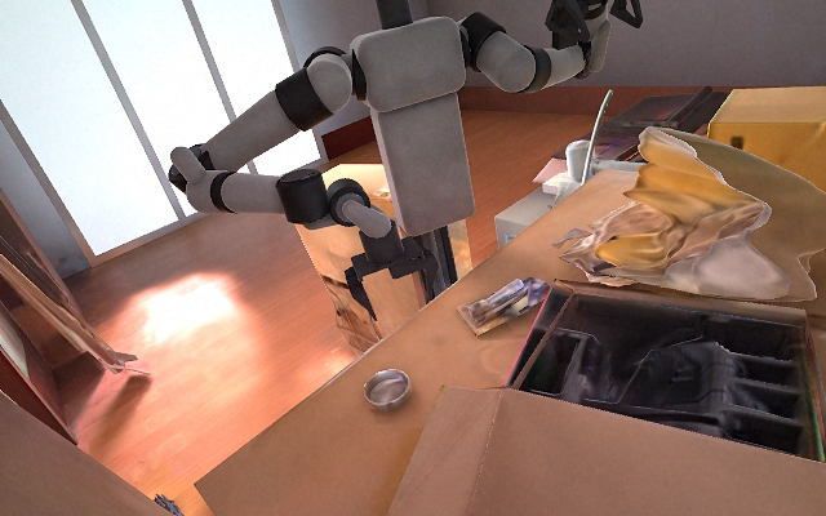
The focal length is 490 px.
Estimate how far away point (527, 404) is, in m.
0.650
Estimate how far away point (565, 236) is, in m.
0.916
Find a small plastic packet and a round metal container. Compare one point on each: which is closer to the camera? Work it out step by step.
Small plastic packet: pixel (509, 296), depth: about 94.9 cm
Round metal container: pixel (381, 388), depth: about 84.7 cm
Comparison: 84.7 < 94.9
Answer: round metal container
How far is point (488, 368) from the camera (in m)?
0.840
